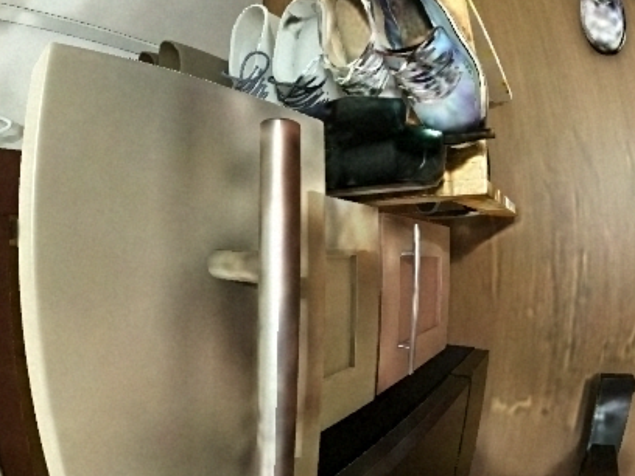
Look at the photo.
The estimated depth of the spot at pixel column 483, row 377 from the camera is 67.4 cm.
Between the spot at pixel column 461, row 5 and the spot at pixel column 72, row 98, the one lying at greater depth is the spot at pixel column 461, row 5.
In this image, the lace-up shoe at column 456, row 89 is behind the spot at pixel column 21, row 451 by roughly 18.4 cm.
From the viewpoint of this photo, the spot at pixel column 455, row 91 is 33.2 cm away.
